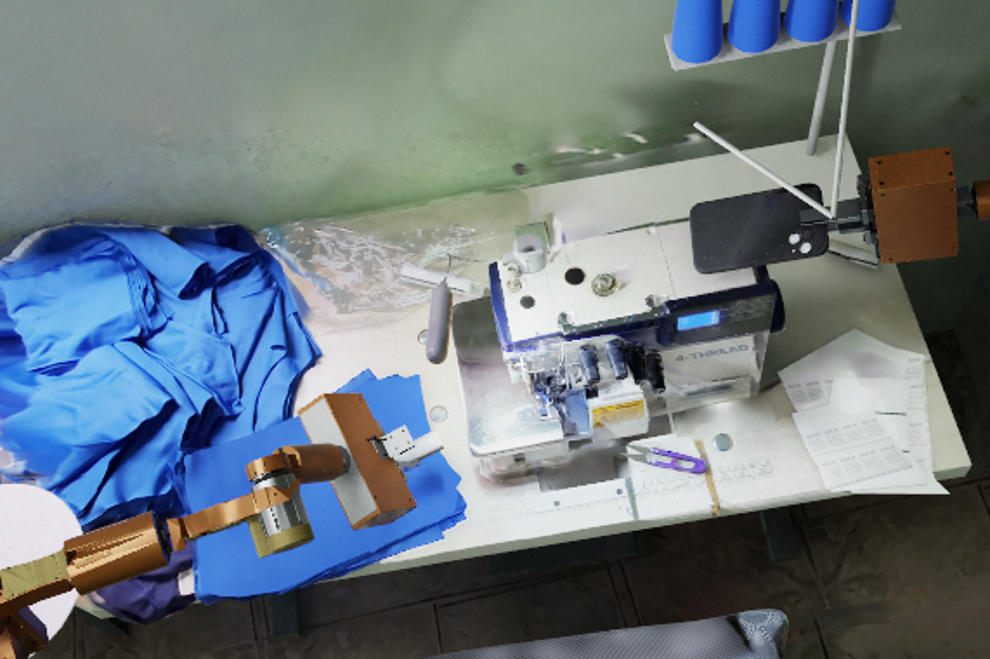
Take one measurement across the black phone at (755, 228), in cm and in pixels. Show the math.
Real size ≈ 12.4 cm
Endpoints: (691, 239), (800, 222)
Size in the image = √((800 − 691)² + (239 − 222)²) = 110 px
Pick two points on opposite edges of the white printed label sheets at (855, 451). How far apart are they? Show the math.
Real size ≈ 10.9 cm
Endpoints: (842, 400), (863, 480)
Size in the image = √((863 − 842)² + (480 − 400)²) = 83 px
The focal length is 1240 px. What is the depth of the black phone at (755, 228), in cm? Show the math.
Distance = focal length × real size ÷ size in the image = 1240 × 12.4 ÷ 110 = 139.8 cm
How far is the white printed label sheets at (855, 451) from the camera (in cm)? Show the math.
Distance = focal length × real size ÷ size in the image = 1240 × 10.9 ÷ 83 = 162.8 cm
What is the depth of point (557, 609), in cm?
233.5
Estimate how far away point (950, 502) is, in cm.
233.0
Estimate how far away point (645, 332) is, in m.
1.470
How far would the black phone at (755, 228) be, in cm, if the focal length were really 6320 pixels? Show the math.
Distance = focal length × real size ÷ size in the image = 6320 × 12.4 ÷ 110 = 712.4 cm
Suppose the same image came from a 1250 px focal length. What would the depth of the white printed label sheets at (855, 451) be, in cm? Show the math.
Distance = focal length × real size ÷ size in the image = 1250 × 10.9 ÷ 83 = 164.2 cm
